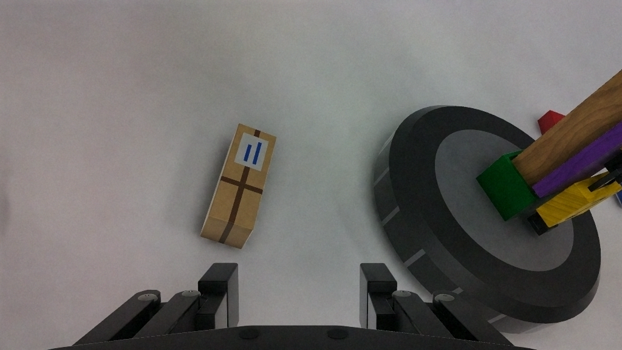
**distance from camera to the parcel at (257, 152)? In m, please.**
0.258 m

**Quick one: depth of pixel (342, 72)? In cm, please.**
36.3 cm

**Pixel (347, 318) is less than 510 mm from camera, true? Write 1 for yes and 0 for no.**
1

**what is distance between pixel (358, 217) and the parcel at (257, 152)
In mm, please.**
77 mm

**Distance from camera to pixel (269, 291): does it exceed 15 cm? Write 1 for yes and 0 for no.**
1

